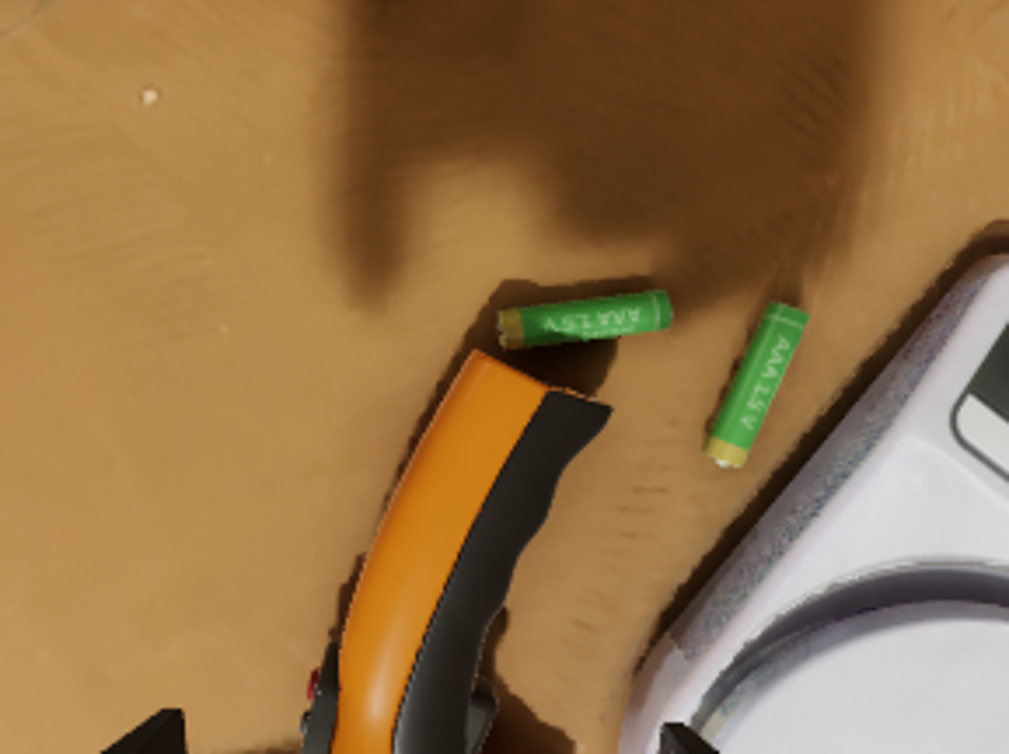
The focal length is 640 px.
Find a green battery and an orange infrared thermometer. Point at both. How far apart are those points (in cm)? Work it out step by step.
Green battery: at (612, 315), depth ≈ 16.4 cm
Orange infrared thermometer: at (507, 434), depth ≈ 14.9 cm
Offset in the image plane ≈ 4.0 cm
Depth offset = 16.4 - 14.9 = 1.5 cm
Total distance = sqrt(offset in the image plane^2 + depth offset^2) = sqrt(4.0^2 + 1.5^2) = 4.3 cm
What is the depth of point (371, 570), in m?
0.15
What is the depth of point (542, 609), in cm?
18.3
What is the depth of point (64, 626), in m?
0.19
